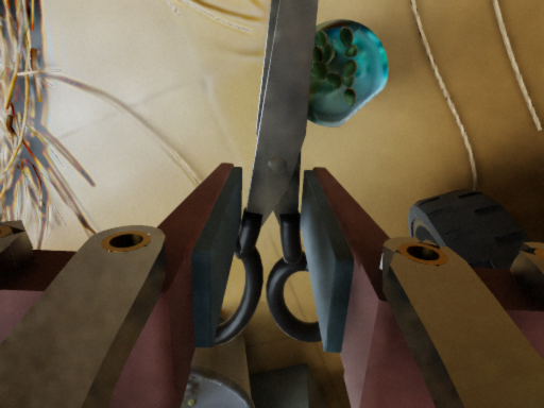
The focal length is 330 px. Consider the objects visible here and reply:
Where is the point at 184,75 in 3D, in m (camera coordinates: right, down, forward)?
(-0.078, -0.114, 0.296)

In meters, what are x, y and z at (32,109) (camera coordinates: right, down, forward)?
(-0.229, -0.090, 0.317)

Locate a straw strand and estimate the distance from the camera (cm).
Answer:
(437, 72), 28.1 cm

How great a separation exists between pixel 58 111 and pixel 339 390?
482 millimetres

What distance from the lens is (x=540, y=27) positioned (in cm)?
26.6

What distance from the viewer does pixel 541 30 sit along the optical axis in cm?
26.7

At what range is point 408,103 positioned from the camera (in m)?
0.296

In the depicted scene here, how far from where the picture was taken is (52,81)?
12.00 inches

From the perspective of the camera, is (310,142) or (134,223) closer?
(310,142)

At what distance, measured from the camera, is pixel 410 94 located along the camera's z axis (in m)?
0.293

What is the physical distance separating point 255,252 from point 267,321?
0.328 metres

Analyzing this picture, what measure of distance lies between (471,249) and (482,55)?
0.580 feet

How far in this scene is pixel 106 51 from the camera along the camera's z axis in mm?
291

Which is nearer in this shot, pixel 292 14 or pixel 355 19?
pixel 292 14

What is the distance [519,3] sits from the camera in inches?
10.23

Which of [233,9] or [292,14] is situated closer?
[292,14]

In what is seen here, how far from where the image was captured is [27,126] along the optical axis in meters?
0.325

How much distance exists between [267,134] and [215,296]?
54 mm

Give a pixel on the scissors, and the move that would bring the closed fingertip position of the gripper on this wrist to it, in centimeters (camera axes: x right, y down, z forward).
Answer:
(272, 177), offset (0.0, -0.6, -0.6)

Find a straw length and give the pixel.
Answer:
(513, 65)
